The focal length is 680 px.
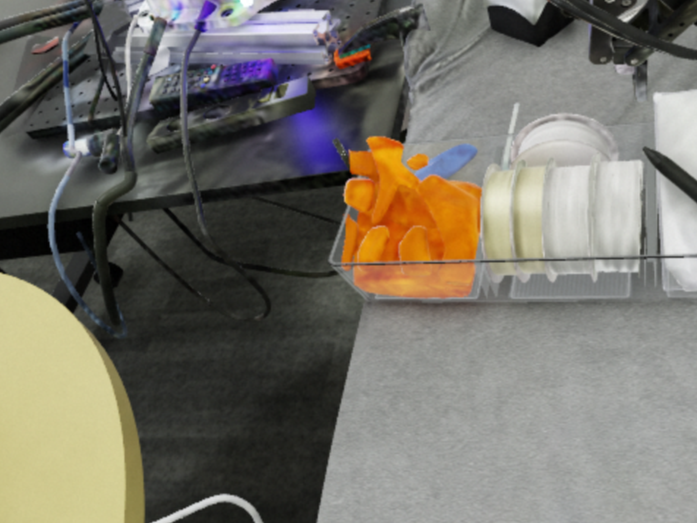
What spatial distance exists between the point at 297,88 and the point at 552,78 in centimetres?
26.7

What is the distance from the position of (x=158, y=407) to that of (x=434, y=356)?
120.8cm

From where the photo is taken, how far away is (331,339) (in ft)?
4.933

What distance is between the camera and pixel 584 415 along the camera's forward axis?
15.98 inches

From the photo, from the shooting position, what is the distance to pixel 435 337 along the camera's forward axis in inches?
19.20

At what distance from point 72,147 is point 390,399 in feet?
1.714

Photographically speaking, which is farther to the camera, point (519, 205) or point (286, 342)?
point (286, 342)

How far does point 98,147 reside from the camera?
0.816 metres

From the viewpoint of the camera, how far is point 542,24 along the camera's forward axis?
0.662 m

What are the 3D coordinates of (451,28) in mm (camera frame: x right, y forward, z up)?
(110, 733, 244)

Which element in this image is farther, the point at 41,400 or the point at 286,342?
the point at 286,342

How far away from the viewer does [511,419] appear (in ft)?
1.388

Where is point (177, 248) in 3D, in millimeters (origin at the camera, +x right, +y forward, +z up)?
(-455, 1912, 31)

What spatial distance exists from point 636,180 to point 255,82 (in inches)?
18.25

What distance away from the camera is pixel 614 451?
15.14 inches

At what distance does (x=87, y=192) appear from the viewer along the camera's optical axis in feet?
2.604

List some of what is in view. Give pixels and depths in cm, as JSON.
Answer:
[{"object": "white spool", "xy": [614, 182], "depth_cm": 41.9}, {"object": "yellow spool", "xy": [524, 235], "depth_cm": 43.9}]

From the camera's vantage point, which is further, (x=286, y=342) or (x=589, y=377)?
(x=286, y=342)
